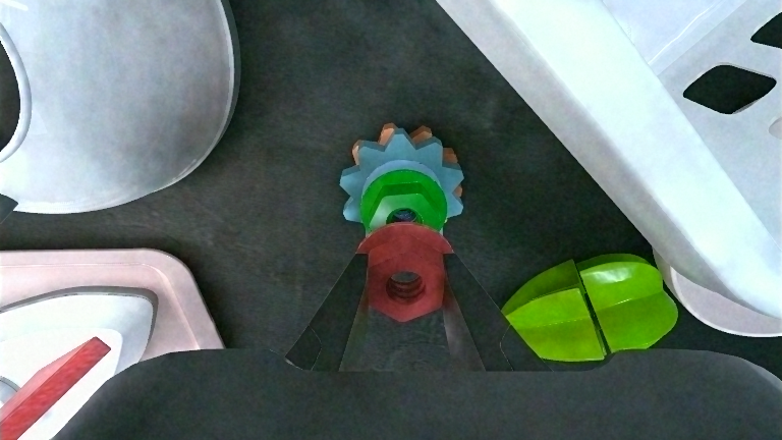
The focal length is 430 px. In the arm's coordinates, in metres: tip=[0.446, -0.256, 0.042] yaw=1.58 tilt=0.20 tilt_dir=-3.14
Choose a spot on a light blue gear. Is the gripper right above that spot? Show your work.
Light blue gear: at (430, 146)
Where the gripper would land: (397, 183)
Error right in the image: about 0.012 m
Error up in the image: about 0.024 m
Image right, in the arm's axes = (cos(yaw), sin(yaw)) = (cos(1.58), sin(1.58)) = (-0.009, 1.000)
Image up, in the arm's axes = (-sin(yaw), cos(yaw)) = (-1.000, -0.009)
Move = error right * image right + error up * image up = 0.012 * (-0.009, 1.000) + 0.024 * (-1.000, -0.009) = (-0.024, 0.012) m
New position = tip + move = (0.446, -0.256) + (-0.024, 0.012) = (0.422, -0.244) m
Length of the move = sqrt((-0.024)^2 + 0.012^2) = 0.027 m
Lined up (within 0.02 m)? 0.027 >= 0.02, so no
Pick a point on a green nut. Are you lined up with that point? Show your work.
Green nut: at (409, 185)
Where the gripper would land: (397, 183)
Error right in the image: about 0.004 m
Error up in the image: about 0.014 m
Image right, in the arm's axes = (cos(yaw), sin(yaw)) = (cos(1.58), sin(1.58)) = (-0.009, 1.000)
Image up, in the arm's axes = (-sin(yaw), cos(yaw)) = (-1.000, -0.009)
Move = error right * image right + error up * image up = 0.004 * (-0.009, 1.000) + 0.014 * (-1.000, -0.009) = (-0.014, 0.004) m
New position = tip + move = (0.446, -0.256) + (-0.014, 0.004) = (0.432, -0.252) m
Length of the move = sqrt((-0.014)^2 + 0.004^2) = 0.015 m
Lined up (within 0.02 m)? 0.015 < 0.02, so yes
